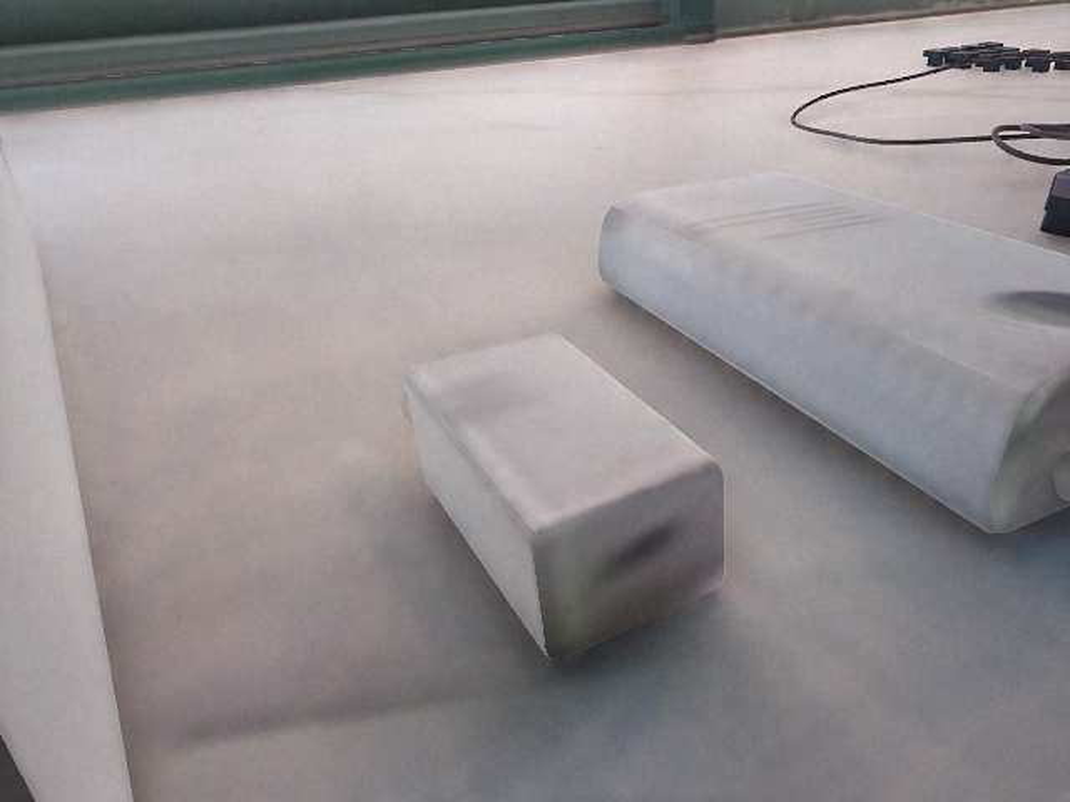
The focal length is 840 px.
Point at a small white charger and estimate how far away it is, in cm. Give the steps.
Location: (554, 441)
Opposite edges: (468, 544), (657, 414)
Apparent span = sqrt((657 - 468)^2 + (544 - 414)^2) = 229 px
Real span ≈ 3.9 cm
Distance from the camera = focal length * real span / apparent span = 840 * 3.9 / 229 = 14.3 cm
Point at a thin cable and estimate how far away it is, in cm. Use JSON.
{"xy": [1055, 129], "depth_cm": 36.4}
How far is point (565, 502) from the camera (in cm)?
12.0
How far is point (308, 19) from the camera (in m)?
0.73
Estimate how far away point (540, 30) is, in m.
0.79
